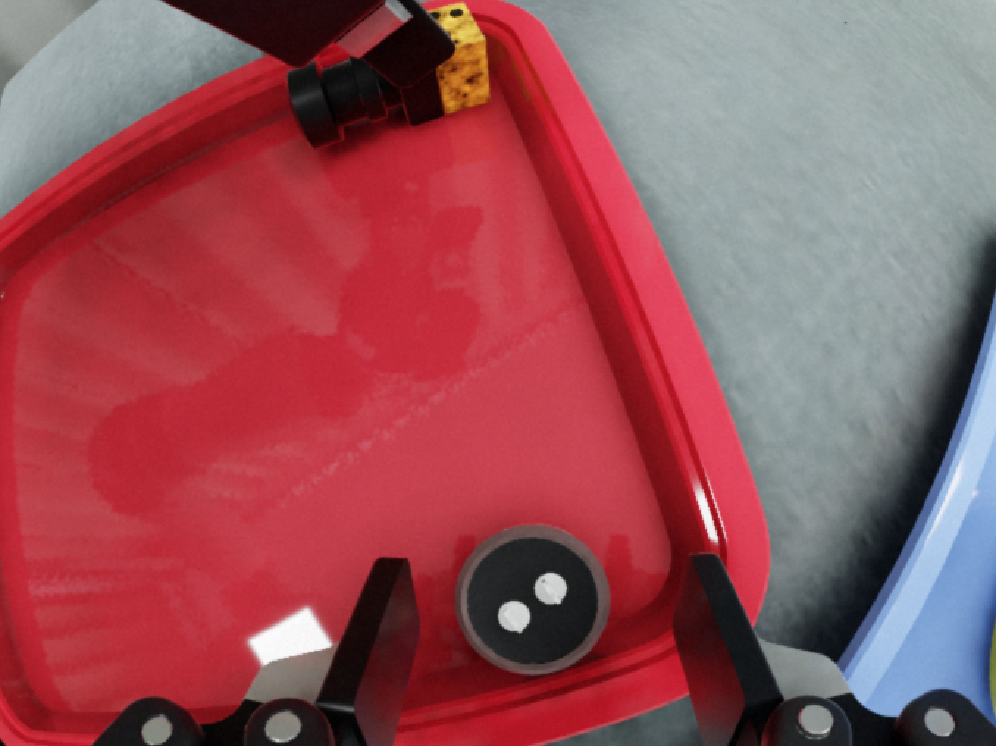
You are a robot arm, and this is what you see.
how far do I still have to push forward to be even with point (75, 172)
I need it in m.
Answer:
Roughly 0.095 meters ahead of the tips.
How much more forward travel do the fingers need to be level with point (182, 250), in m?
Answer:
About 0.093 meters along the axis.
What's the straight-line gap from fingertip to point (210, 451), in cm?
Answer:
That's about 12.2 centimeters.
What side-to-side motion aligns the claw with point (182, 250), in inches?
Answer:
5.6 inches left to line up with point (182, 250).
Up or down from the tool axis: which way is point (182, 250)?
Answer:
The gripper should go up.
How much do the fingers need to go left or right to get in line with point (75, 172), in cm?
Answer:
21.3 centimeters left, more or less.
